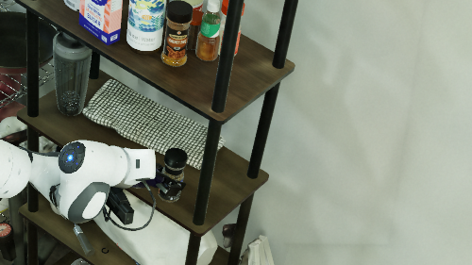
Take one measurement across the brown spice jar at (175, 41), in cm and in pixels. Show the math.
Real span ≈ 4.9 cm
Opposite edges: (164, 40), (186, 42)
Span in the image = √((186 - 164)² + (42 - 40)²) = 22 px
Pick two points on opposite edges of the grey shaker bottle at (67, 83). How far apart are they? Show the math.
Real span ≈ 7.9 cm
Opposite edges: (54, 82), (87, 86)
Span in the image = √((87 - 54)² + (86 - 82)²) = 33 px
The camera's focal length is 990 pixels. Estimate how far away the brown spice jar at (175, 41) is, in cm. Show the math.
Depth = focal length × real span / span in the image = 990 × 4.9 / 22 = 220.5 cm
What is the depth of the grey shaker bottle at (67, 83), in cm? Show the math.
Depth = focal length × real span / span in the image = 990 × 7.9 / 33 = 237.0 cm
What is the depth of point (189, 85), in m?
2.148
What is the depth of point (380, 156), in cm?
242.2
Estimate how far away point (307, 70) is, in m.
2.409
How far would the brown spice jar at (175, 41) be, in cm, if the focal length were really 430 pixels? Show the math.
Depth = focal length × real span / span in the image = 430 × 4.9 / 22 = 95.8 cm
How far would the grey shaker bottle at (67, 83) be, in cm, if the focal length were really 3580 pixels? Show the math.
Depth = focal length × real span / span in the image = 3580 × 7.9 / 33 = 857.0 cm
